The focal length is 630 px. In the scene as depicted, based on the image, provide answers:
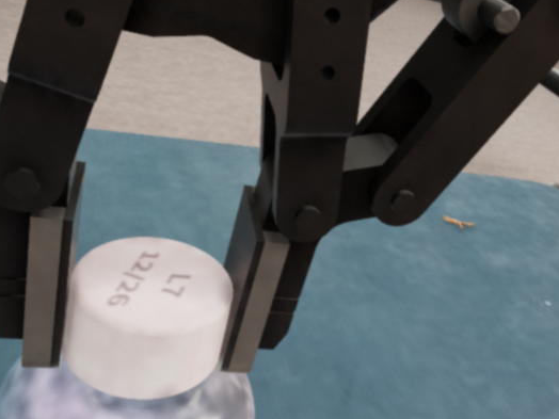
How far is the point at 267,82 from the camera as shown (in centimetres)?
12.2

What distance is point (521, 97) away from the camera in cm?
11.2

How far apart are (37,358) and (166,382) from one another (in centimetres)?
2.5

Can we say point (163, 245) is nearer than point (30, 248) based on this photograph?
No

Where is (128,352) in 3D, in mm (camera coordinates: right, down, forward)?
(-27, 26, 121)

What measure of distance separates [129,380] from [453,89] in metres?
0.082

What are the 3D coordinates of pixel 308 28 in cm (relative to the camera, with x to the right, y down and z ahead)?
(0.5, -2.8, 9.5)

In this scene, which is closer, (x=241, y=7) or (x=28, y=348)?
(x=241, y=7)

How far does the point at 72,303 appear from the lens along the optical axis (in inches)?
4.94

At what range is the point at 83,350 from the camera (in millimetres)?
125

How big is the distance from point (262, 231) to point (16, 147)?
0.148 feet

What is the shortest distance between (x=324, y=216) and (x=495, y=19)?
1.86 inches

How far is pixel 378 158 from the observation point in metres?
0.124

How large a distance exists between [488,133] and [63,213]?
78mm

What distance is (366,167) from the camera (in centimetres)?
12.1

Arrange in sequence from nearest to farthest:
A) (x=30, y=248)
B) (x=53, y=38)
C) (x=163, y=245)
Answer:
(x=53, y=38)
(x=30, y=248)
(x=163, y=245)

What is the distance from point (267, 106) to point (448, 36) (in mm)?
39

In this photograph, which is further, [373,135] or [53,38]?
[373,135]

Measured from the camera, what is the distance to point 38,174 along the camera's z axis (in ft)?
0.351

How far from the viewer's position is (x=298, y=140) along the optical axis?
110 mm

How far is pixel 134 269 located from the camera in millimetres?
133

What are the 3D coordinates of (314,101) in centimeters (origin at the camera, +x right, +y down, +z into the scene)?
(0.6, -1.8, 10.1)

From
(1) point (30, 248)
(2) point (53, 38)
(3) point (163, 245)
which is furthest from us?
(3) point (163, 245)
